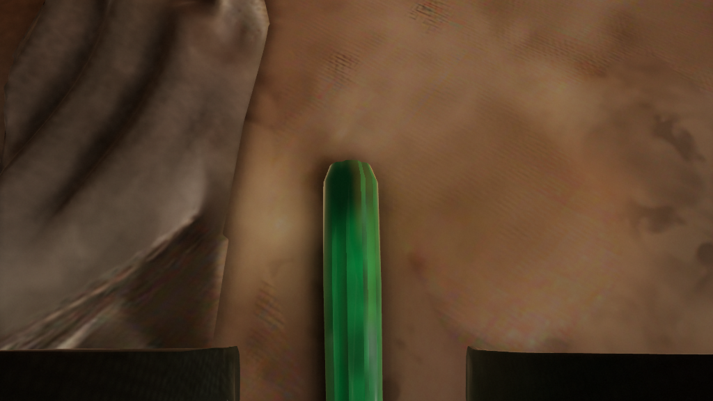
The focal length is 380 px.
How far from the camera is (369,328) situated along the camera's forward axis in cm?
10.6

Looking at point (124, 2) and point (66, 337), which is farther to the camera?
point (124, 2)

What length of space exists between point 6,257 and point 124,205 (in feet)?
0.11

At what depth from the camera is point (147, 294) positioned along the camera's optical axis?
11.4 centimetres

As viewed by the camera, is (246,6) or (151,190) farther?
(246,6)

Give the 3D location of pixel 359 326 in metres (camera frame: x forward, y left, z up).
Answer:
(0.104, -0.001, -0.035)

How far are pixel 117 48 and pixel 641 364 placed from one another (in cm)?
16.1

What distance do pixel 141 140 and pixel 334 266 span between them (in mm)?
72

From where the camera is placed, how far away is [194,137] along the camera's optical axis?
12.6 cm

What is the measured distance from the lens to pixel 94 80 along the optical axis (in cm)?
12.5

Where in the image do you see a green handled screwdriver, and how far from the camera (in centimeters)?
[348,314], 10.5 centimeters

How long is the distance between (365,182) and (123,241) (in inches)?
3.05

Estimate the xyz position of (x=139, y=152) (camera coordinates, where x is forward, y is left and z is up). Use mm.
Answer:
(117, 68, 15)

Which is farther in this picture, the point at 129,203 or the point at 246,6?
the point at 246,6

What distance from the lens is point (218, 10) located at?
6.01 inches

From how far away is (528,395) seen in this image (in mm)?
47

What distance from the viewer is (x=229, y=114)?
135mm

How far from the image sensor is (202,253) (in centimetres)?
11.9
